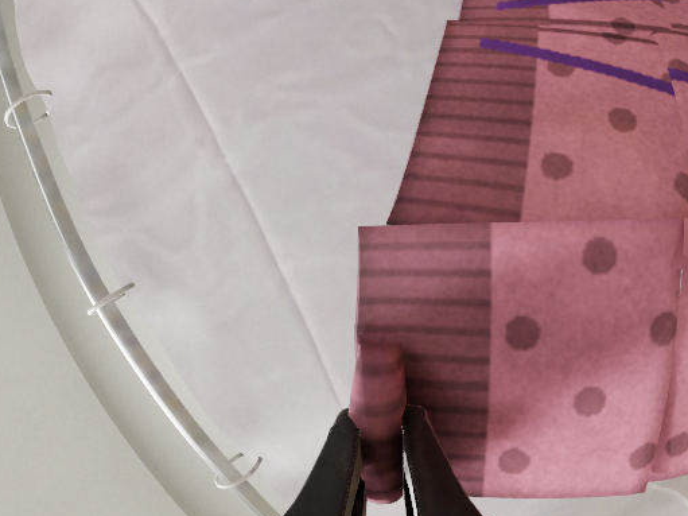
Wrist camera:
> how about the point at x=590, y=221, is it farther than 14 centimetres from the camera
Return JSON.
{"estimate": false}
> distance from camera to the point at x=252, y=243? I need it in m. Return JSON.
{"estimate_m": 0.268}
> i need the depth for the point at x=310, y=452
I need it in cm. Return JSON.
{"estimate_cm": 29.9}
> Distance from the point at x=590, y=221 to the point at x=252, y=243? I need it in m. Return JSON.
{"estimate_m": 0.217}
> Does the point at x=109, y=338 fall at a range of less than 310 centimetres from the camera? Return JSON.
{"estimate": true}
